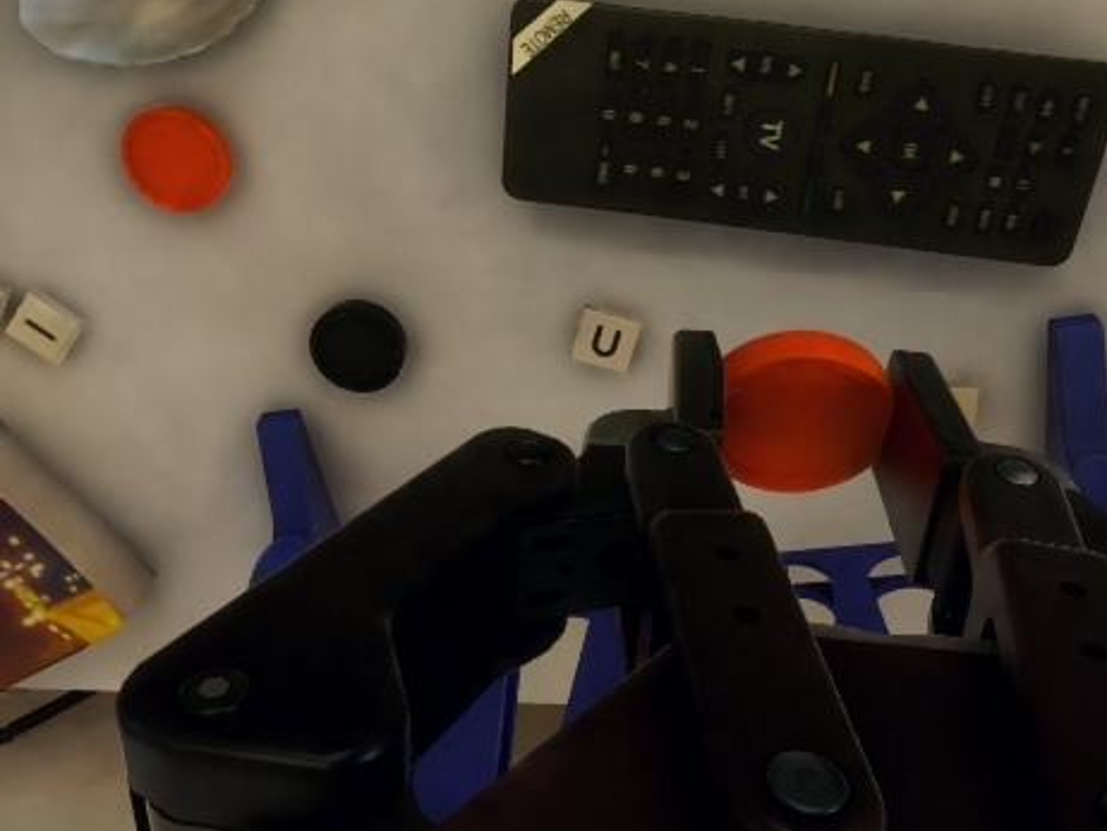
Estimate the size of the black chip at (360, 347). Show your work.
True span ≈ 3.1 cm
Endpoints: (324, 311), (393, 380)
Span in the image = √((393 − 324)² + (380 − 311)²) = 98 px
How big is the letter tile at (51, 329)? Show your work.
True span ≈ 2.0 cm
Endpoints: (19, 309), (71, 343)
Span in the image = √((71 − 19)² + (343 − 309)²) = 62 px
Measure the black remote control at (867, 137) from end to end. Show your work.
True span ≈ 15.9 cm
Endpoints: (506, 92), (1099, 166)
Span in the image = √((1099 − 506)² + (166 − 92)²) = 598 px
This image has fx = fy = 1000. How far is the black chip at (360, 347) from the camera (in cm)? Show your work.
Depth = focal length × true span ÷ span in the image = 1000 × 3.1 ÷ 98 = 31.6 cm
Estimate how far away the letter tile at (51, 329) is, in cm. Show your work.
Depth = focal length × true span ÷ span in the image = 1000 × 2.0 ÷ 62 = 32.3 cm
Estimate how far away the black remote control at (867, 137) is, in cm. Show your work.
Depth = focal length × true span ÷ span in the image = 1000 × 15.9 ÷ 598 = 26.6 cm
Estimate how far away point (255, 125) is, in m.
0.305
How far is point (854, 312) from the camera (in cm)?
31.9
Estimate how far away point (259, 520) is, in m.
0.373
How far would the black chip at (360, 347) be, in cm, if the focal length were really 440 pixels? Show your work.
Depth = focal length × true span ÷ span in the image = 440 × 3.1 ÷ 98 = 13.9 cm
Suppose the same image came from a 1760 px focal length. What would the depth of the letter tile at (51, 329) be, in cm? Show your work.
Depth = focal length × true span ÷ span in the image = 1760 × 2.0 ÷ 62 = 56.8 cm
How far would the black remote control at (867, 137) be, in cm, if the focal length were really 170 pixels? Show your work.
Depth = focal length × true span ÷ span in the image = 170 × 15.9 ÷ 598 = 4.5 cm
